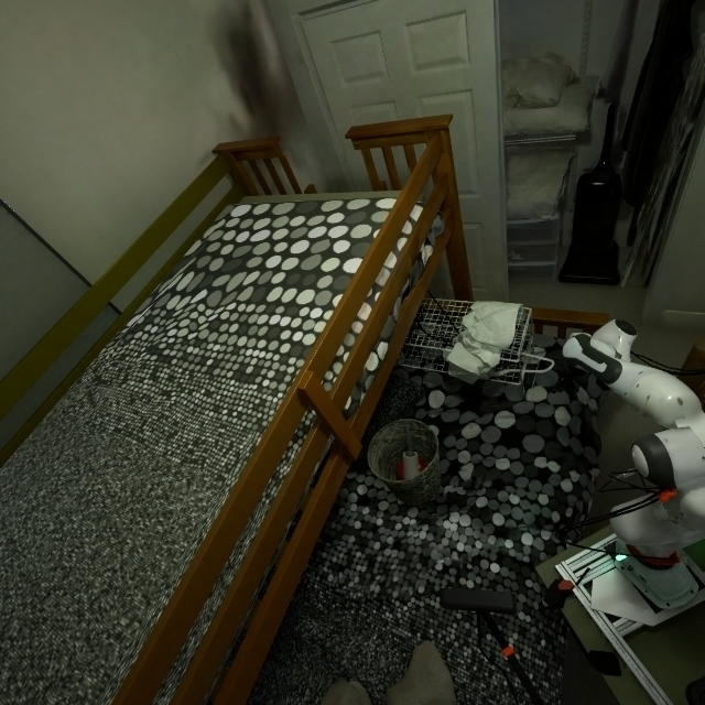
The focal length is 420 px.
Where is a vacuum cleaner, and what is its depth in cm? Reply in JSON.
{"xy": [602, 203], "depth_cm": 275.7}
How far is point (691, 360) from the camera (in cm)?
198.3
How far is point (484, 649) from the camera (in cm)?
137.0
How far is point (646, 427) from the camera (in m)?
2.347
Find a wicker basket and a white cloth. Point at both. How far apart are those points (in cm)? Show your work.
Wicker basket: at (407, 494), depth ~ 161.5 cm
White cloth: at (481, 336), depth ~ 162.1 cm
Difference across the image ~ 66.7 cm
Depth difference = 162.1 - 161.5 = 0.6 cm
Straight-line distance = sqrt(difference across the image**2 + depth difference**2) = sqrt(66.7**2 + 0.6**2) = 66.7 cm
